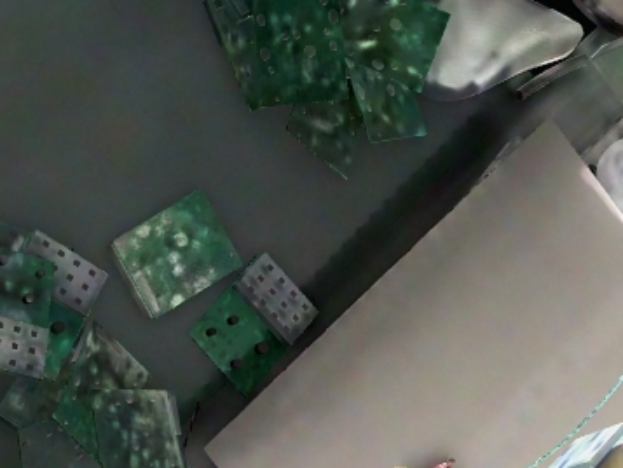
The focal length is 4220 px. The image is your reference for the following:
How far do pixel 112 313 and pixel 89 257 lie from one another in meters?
0.038

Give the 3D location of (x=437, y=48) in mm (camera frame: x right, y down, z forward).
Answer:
(82, -122, 2767)

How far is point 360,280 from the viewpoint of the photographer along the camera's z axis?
2.762m

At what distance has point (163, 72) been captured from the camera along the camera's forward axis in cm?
271.9

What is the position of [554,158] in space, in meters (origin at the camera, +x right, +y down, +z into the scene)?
(0.163, -0.051, 2.838)

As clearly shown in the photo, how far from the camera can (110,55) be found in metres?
2.701

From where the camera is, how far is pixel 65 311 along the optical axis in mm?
2621

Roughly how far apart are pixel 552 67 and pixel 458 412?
273 millimetres

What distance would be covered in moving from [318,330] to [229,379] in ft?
0.260

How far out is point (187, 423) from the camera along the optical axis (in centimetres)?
266.8

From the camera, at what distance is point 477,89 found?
9.305ft

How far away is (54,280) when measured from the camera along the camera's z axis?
2.616m

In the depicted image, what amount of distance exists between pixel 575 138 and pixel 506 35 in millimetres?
92

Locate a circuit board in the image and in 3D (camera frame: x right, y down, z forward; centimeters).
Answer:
(283, 309), at (-1.8, 4.9, 271.4)

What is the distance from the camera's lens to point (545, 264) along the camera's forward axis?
2.814 metres
